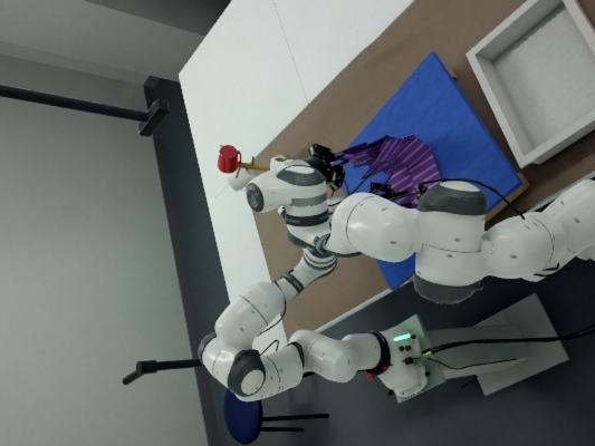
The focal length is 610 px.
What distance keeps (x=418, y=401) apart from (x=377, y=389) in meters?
0.25

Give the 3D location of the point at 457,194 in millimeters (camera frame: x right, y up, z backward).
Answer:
(266, 48, -1020)

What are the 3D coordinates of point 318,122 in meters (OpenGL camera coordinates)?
(0.078, 0.373, -2.256)

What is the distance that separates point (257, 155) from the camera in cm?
255.3

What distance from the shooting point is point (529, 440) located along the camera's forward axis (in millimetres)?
2331

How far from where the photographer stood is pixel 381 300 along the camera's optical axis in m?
2.97

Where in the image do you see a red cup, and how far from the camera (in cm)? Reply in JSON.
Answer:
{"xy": [227, 160], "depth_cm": 218.7}

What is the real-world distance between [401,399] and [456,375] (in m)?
0.27

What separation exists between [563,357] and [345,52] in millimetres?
1361

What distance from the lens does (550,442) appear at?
7.434 ft

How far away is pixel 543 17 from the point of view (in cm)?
157.3

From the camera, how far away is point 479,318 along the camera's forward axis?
8.324 ft

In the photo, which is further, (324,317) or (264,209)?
(324,317)

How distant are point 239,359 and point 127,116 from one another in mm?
650

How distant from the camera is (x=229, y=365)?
5.013 ft

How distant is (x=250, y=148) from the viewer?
2598 millimetres

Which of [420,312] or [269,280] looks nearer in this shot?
[269,280]

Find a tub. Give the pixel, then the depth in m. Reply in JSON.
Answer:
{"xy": [524, 80], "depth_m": 1.606}

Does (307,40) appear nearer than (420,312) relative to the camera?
Yes
